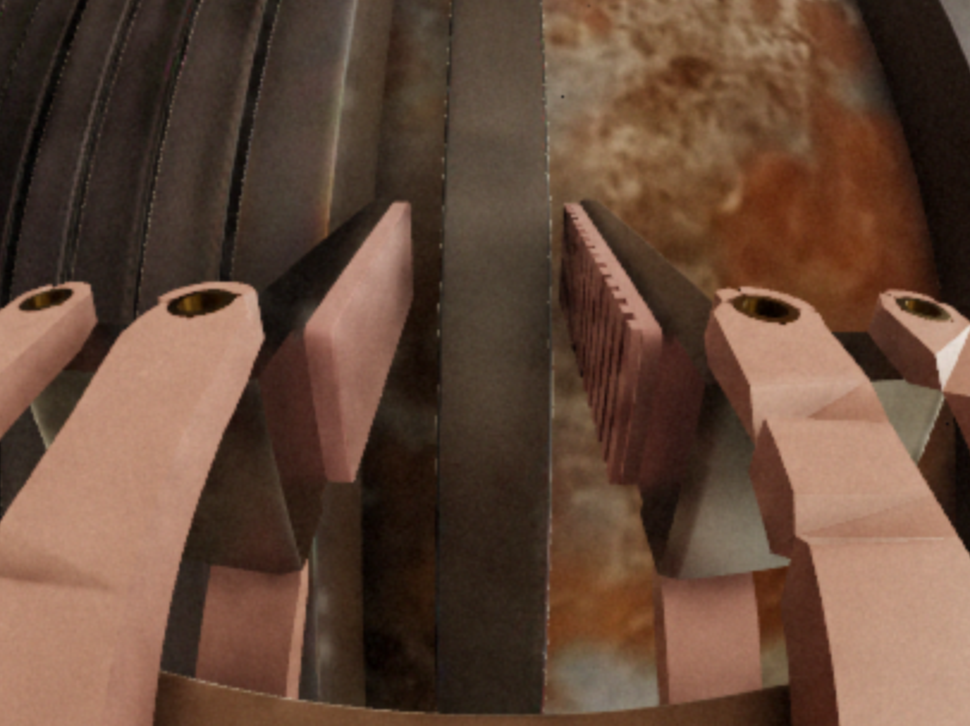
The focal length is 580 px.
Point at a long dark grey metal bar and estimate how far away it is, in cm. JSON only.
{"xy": [512, 364], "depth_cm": 9.1}
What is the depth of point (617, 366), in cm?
6.0
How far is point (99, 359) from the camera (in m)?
0.043
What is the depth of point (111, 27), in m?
0.111
